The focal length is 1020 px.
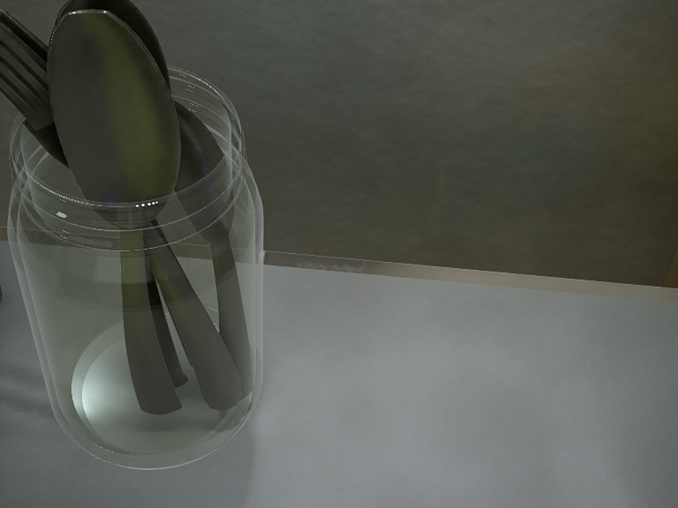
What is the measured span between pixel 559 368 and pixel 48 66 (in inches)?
9.59

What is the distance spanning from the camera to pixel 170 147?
1.027ft

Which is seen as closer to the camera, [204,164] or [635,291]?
[204,164]

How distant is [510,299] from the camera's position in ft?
1.485

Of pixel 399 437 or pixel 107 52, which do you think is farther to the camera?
pixel 399 437

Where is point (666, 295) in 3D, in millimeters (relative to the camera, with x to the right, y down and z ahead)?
(147, 18, 460)

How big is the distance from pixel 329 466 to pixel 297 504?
2.0 centimetres

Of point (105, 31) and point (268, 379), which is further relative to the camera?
point (268, 379)

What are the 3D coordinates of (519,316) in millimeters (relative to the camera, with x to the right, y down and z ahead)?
(79, 27, 446)

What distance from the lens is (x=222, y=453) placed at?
0.391 metres

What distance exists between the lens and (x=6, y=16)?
0.303 meters

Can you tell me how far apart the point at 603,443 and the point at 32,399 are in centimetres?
22.6

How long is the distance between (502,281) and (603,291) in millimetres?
45

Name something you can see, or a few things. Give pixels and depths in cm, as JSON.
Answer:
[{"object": "spoon", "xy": [134, 142], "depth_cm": 31.7}, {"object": "clear glass jar", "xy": [109, 279], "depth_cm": 30.3}]

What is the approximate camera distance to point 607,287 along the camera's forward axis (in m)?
0.461

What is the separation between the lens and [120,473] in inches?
15.07

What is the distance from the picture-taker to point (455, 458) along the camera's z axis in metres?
0.396

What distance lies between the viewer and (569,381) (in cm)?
42.4
